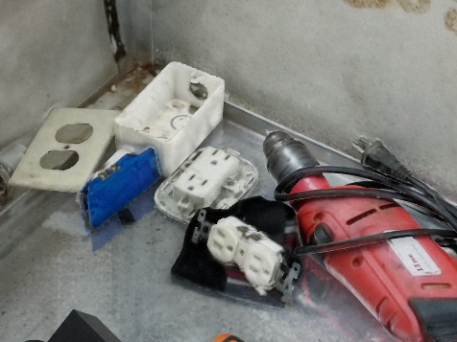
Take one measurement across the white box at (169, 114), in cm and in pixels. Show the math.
Physical size ≈ 7.3 cm
Edges: (143, 89), (199, 143)
Size in pixels = sqrt((199 - 143)^2 + (143 - 89)^2) = 78 px
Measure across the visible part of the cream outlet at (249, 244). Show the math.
Physical size ≈ 3.6 cm
Edges: (237, 266), (258, 229)
Size in pixels = sqrt((258 - 237)^2 + (266 - 229)^2) = 43 px
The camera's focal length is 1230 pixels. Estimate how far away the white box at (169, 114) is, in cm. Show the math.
Depth = focal length * physical size / size in pixels = 1230 * 7.3 / 78 = 115.1 cm
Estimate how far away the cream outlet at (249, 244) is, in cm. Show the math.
Depth = focal length * physical size / size in pixels = 1230 * 3.6 / 43 = 103.0 cm
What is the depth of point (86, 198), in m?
1.086
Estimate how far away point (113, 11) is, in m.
1.188
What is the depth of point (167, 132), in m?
1.175
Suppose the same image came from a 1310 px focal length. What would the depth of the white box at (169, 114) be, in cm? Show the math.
Depth = focal length * physical size / size in pixels = 1310 * 7.3 / 78 = 122.6 cm
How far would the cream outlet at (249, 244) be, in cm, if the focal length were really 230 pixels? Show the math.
Depth = focal length * physical size / size in pixels = 230 * 3.6 / 43 = 19.3 cm
